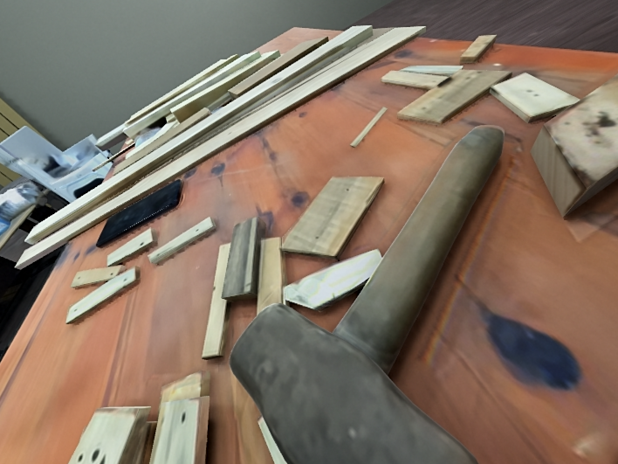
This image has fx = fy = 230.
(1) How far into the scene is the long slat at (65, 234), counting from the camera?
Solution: 406 mm
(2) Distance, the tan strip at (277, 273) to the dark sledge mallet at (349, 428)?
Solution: 121 mm
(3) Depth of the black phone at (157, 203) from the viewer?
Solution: 356 mm
